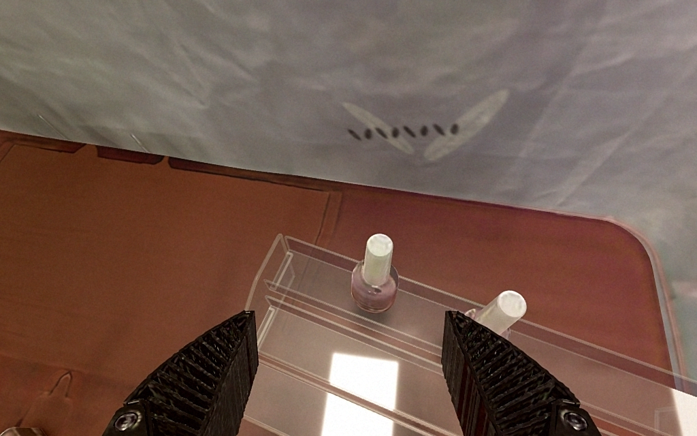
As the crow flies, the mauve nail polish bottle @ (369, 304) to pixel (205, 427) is 7.0 inches.
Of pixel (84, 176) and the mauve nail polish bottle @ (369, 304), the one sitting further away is pixel (84, 176).
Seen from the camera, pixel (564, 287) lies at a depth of 14.0 inches.
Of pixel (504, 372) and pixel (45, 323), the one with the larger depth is pixel (45, 323).
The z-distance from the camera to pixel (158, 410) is 4.1 inches.
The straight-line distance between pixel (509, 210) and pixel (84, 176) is 18.0 inches.
